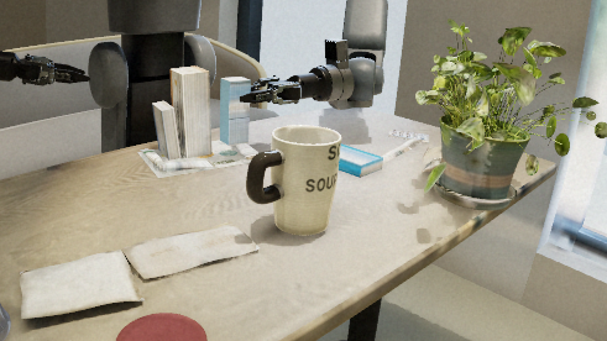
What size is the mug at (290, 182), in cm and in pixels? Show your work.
True size: about 14.7 cm
Edge pixels: (285, 231), (298, 125)
Size in the image = sqrt((298 - 285)^2 + (231 - 125)^2) = 107 px
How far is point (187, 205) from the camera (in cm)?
68.8
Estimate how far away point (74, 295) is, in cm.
44.9
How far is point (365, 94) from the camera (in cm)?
97.5
